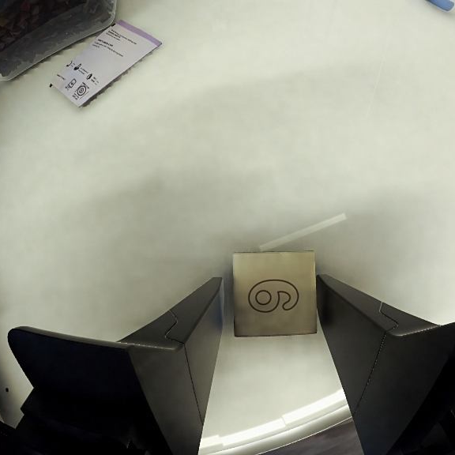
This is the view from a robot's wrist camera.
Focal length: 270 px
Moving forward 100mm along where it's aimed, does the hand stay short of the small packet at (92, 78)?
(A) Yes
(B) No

(B) No

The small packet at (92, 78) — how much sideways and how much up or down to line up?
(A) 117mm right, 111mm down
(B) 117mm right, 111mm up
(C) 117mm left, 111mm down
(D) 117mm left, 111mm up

(D) 117mm left, 111mm up

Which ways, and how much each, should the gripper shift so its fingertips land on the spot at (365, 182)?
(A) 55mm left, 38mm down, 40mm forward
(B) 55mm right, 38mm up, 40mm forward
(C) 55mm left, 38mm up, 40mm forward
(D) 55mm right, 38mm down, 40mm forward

(B) 55mm right, 38mm up, 40mm forward

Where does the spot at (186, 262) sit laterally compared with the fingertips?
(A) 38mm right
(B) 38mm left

(B) 38mm left

